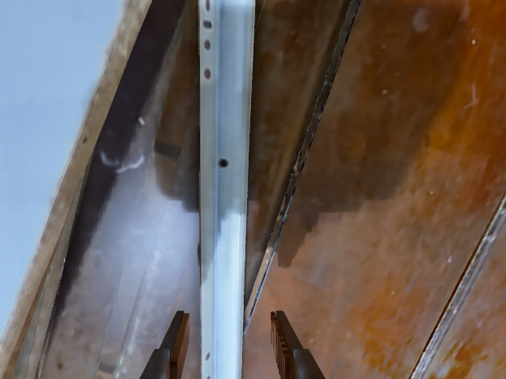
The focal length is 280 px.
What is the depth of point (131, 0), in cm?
8.0
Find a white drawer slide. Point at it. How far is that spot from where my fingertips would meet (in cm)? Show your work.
Where the fingertips would meet: pixel (230, 325), depth: about 15.0 cm
White drawer slide: pixel (227, 220), depth: about 17.1 cm
Forward = object depth - fingertip depth = 17.1 - 15.0 = 2.1 cm
Right of the fingertips: about -0.2 cm
Down from the fingertips: about -5.2 cm
Straight-line distance = sqrt(forward^2 + right^2 + down^2) = sqrt(2.1^2 + (-0.2)^2 + (-5.2)^2) = 5.6 cm
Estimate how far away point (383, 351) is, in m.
0.197
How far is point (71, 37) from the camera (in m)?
0.081
